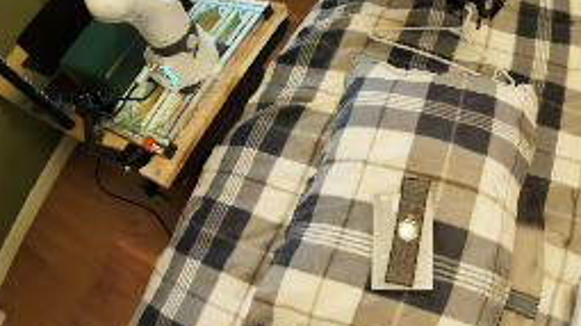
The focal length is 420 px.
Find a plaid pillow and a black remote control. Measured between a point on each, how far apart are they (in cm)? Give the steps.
Plaid pillow: at (470, 121), depth ≈ 77.3 cm
Black remote control: at (404, 245), depth ≈ 69.1 cm
Gap across the image ≈ 28.7 cm
Depth gap = 77.3 - 69.1 = 8.2 cm
Distance = √(gap across the image² + depth gap²) = √(28.7² + 8.2²) = 29.8 cm
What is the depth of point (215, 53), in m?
1.00
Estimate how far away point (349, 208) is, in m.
0.77
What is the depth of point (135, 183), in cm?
189.1
